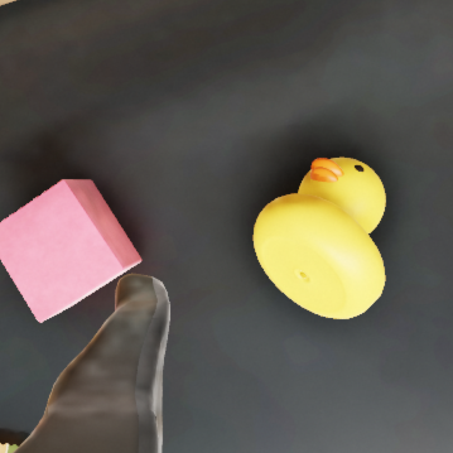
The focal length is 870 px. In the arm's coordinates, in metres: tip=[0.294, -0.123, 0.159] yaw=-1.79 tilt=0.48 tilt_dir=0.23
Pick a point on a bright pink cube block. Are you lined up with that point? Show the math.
Bright pink cube block: pixel (51, 251)
Going straight down, the gripper lands at: (368, 248)
Gap right in the picture ≈ -0.102 m
Gap up in the picture ≈ -0.004 m
Picture right, in the arm's axes = (cos(yaw), sin(yaw)) = (cos(-1.79), sin(-1.79)) = (-0.217, -0.976)
Picture up, in the arm's axes = (-sin(yaw), cos(yaw)) = (0.976, -0.217)
Move = gap right × picture right + gap up × picture up = -0.102 × (-0.217, -0.976) + (-0.004) × (0.976, -0.217) = (0.018, 0.100) m
Goal = tip + move = (0.294, -0.123) + (0.018, 0.100) = (0.312, -0.023) m
Distance to move = √(0.018² + 0.100²) = 0.102 m
Lined up (within 0.02 m)? 0.102 ≥ 0.02, so no
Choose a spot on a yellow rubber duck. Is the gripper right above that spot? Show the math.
Yellow rubber duck: pixel (313, 239)
Going straight down, the gripper lands at: (368, 248)
Gap right in the picture ≈ -0.016 m
Gap up in the picture ≈ 0.003 m
Picture right, in the arm's axes = (cos(yaw), sin(yaw)) = (cos(-1.79), sin(-1.79)) = (-0.217, -0.976)
Picture up, in the arm's axes = (-sin(yaw), cos(yaw)) = (0.976, -0.217)
Move = gap right × picture right + gap up × picture up = -0.016 × (-0.217, -0.976) + 0.003 × (0.976, -0.217) = (0.006, 0.015) m
Goal = tip + move = (0.294, -0.123) + (0.006, 0.015) = (0.300, -0.108) m
Distance to move = √(0.006² + 0.015²) = 0.016 m
Lined up (within 0.02 m)? 0.016 < 0.02, so yes
